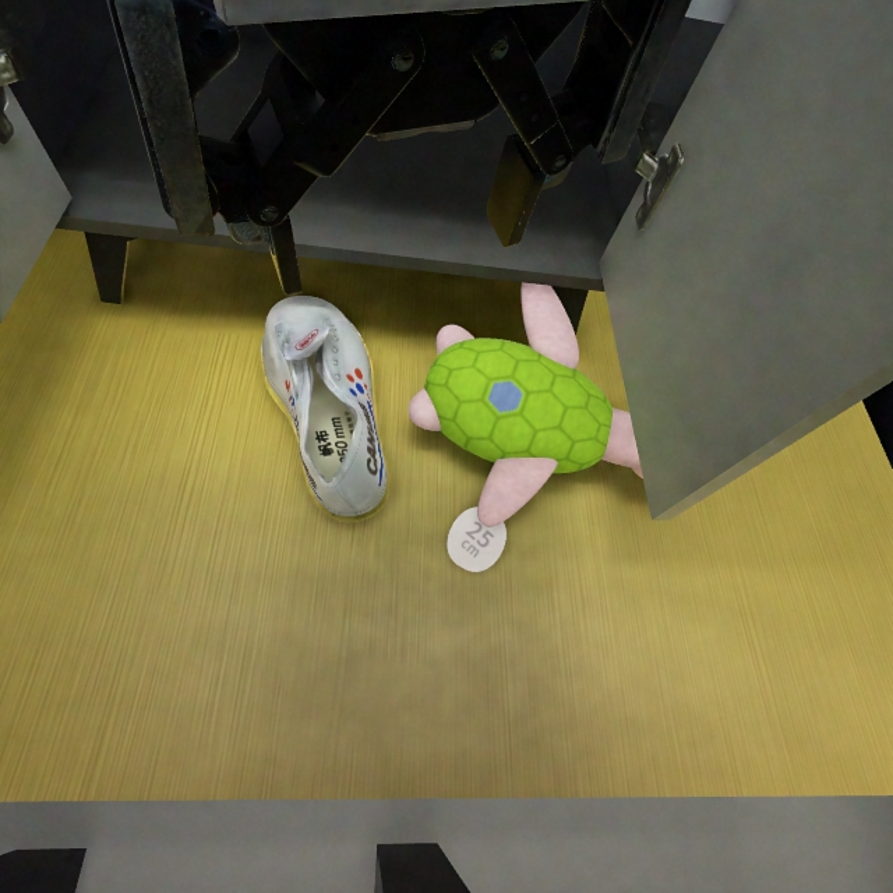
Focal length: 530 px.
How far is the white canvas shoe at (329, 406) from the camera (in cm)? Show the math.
True size: about 8.7 cm
Endpoints: (290, 423), (375, 388)
Apparent size = sqrt((375 - 290)^2 + (423 - 388)^2) = 92 px
Distance = focal length * true size / apparent size = 530 * 8.7 / 92 = 50.1 cm
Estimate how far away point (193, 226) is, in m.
0.145
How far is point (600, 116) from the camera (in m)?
0.174
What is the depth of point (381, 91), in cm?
12.9
